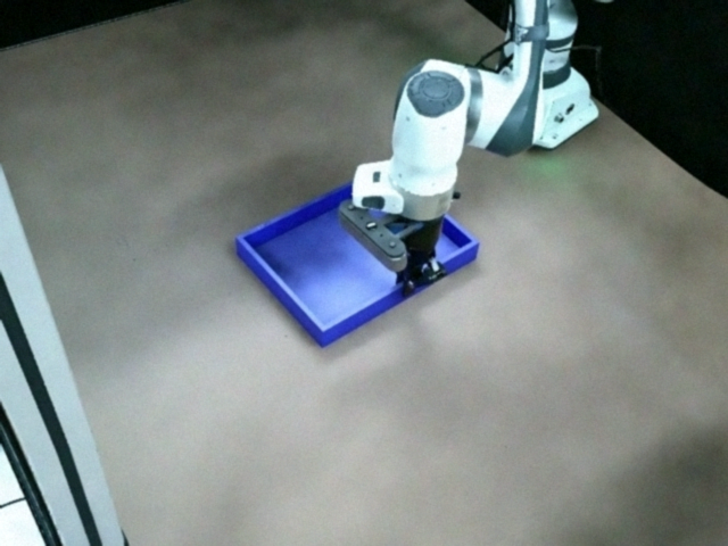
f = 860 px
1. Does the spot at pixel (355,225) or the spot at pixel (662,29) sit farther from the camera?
That would be the spot at pixel (662,29).
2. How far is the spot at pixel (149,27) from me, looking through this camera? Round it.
1.7 m or so.
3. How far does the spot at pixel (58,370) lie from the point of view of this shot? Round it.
Its depth is about 0.5 m.
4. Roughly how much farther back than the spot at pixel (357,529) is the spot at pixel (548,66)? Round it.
0.4 m, approximately.
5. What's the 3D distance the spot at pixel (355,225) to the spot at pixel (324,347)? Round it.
Around 0.2 m.
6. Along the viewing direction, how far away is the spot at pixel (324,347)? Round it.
Looks like 1.2 m.
